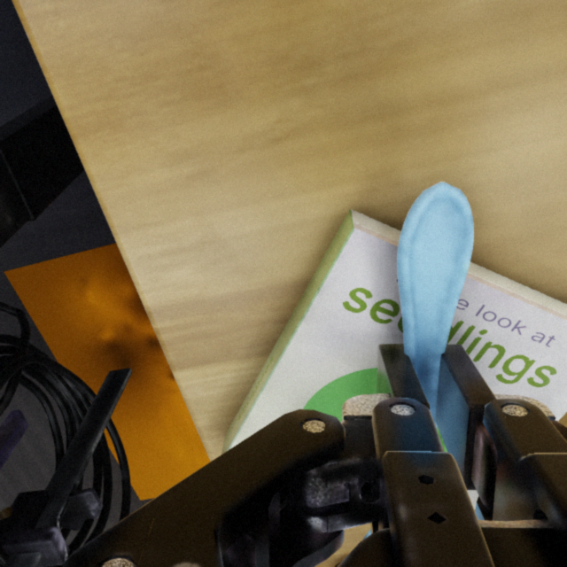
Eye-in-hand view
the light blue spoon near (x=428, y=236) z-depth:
14 centimeters.
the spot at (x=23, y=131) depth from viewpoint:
59 centimeters.
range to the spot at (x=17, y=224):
56 centimeters.
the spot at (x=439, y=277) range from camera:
15 centimeters.
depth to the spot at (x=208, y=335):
20 centimeters.
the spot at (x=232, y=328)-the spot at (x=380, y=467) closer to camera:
The spot at (x=380, y=467).
